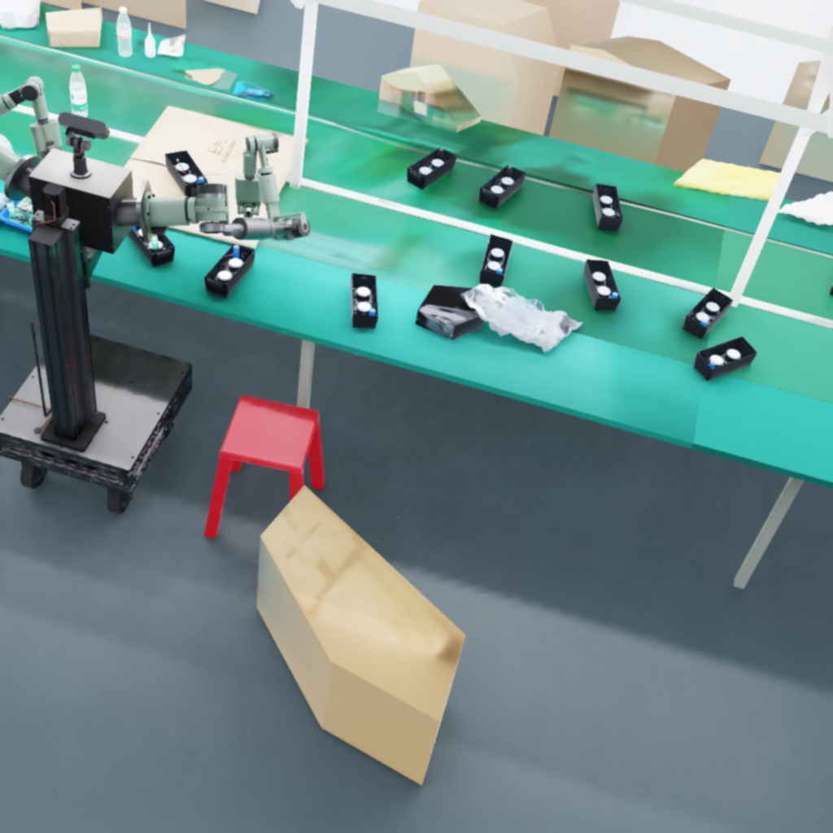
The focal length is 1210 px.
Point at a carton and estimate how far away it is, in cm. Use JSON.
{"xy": [399, 93], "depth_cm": 520.5}
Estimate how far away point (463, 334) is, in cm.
439.6
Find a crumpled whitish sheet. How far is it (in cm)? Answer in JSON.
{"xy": [545, 324], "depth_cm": 440.1}
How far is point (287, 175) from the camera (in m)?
4.855
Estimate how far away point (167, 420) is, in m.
4.596
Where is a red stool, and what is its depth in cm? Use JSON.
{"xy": [255, 428], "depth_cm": 438.0}
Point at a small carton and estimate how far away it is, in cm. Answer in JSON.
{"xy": [74, 23], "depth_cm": 536.4}
